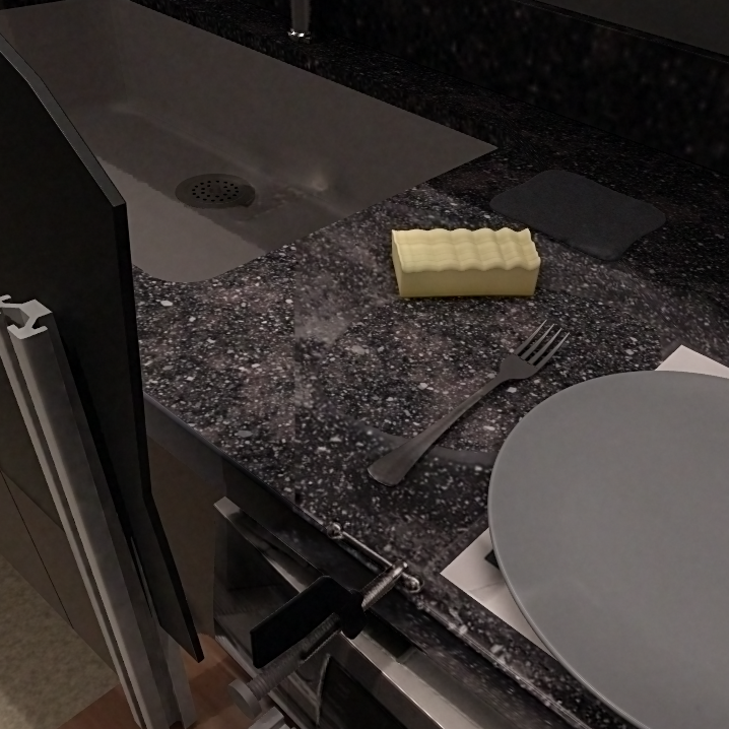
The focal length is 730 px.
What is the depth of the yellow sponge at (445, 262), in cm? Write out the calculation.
True size: about 11.1 cm
Opposite edges: (393, 263), (540, 261)
Size in the image = sqrt((540 - 393)^2 + (263 - 261)^2) = 147 px
Depth = focal length * true size / size in the image = 730 * 11.1 / 147 = 55.1 cm
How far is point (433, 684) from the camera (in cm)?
38.5
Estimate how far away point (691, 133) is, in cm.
76.8
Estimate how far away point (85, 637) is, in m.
1.16
